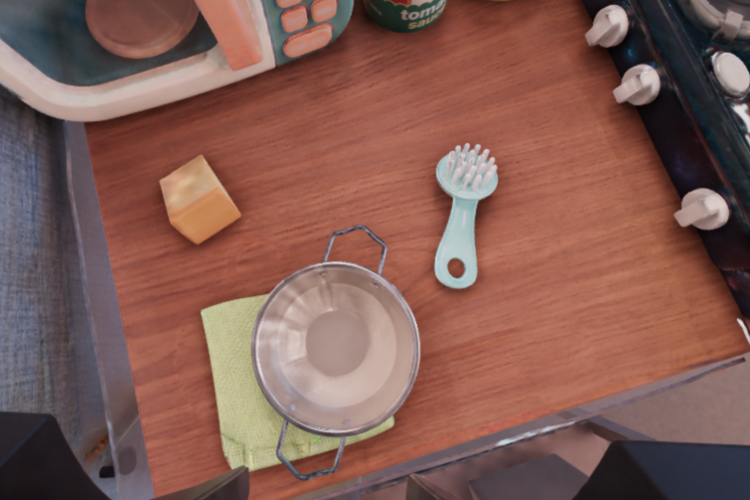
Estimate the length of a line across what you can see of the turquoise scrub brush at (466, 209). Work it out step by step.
Real size ~ 9.6 cm
Opposite edges: (465, 287), (467, 143)
Size in the image = sqrt((467 - 465)**2 + (287 - 143)**2) = 144 px
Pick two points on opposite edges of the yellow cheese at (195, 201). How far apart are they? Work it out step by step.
Real size ~ 4.1 cm
Opposite edges: (168, 219), (221, 184)
Size in the image = sqrt((221 - 168)**2 + (219 - 184)**2) = 64 px
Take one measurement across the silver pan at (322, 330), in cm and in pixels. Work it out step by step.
Real size ~ 9.8 cm
Opposite edges: (271, 291), (393, 413)
Size in the image = sqrt((393 - 271)**2 + (413 - 291)**2) = 173 px
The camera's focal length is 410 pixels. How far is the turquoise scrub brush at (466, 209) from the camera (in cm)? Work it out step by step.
Depth = focal length * real size / size in the image = 410 * 9.6 / 144 = 27.3 cm
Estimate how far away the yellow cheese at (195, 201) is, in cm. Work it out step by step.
Depth = focal length * real size / size in the image = 410 * 4.1 / 64 = 26.3 cm
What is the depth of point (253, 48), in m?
0.26
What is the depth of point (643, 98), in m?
0.27
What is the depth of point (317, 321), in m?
0.27
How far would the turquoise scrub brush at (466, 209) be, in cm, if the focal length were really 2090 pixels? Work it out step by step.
Depth = focal length * real size / size in the image = 2090 * 9.6 / 144 = 139.3 cm
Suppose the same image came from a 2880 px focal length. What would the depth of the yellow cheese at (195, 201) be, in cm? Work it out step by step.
Depth = focal length * real size / size in the image = 2880 * 4.1 / 64 = 184.5 cm
